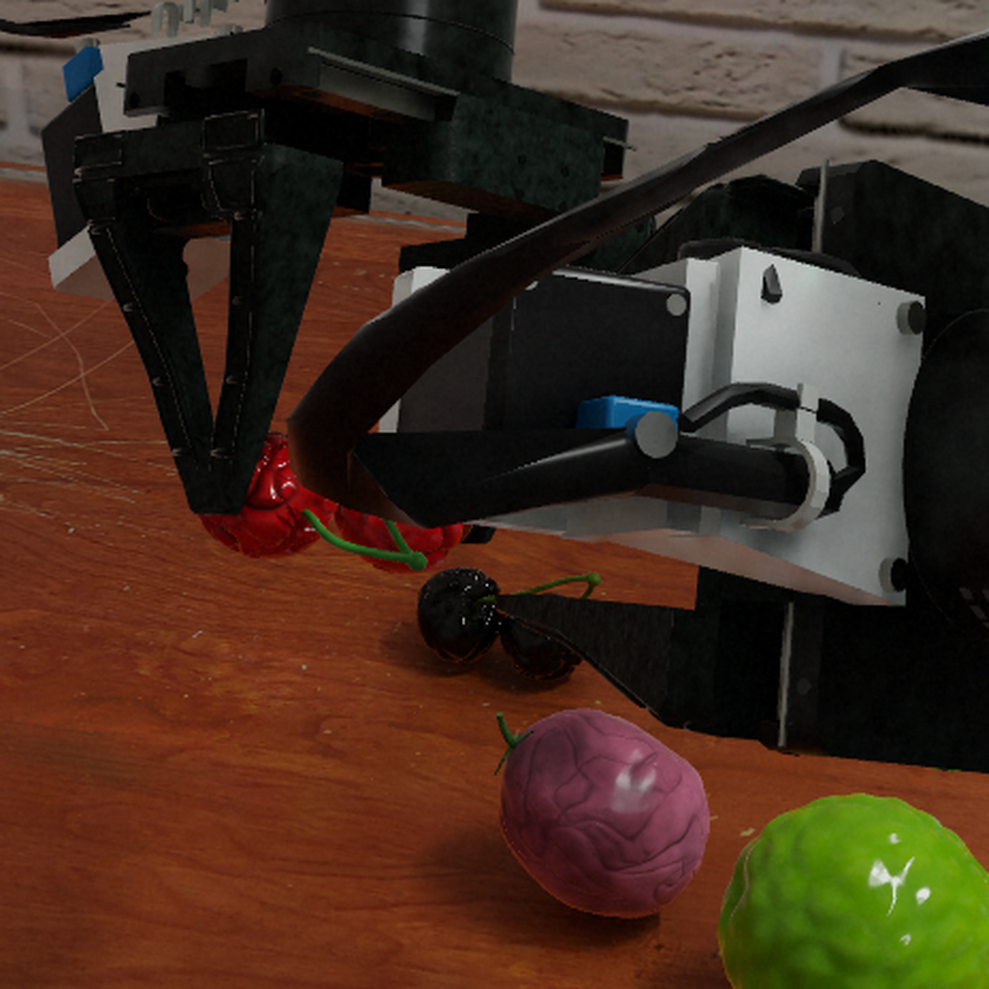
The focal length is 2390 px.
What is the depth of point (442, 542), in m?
0.54
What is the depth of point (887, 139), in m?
1.13
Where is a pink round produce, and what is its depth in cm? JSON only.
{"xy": [649, 830], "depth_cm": 64.8}
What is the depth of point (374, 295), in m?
1.07
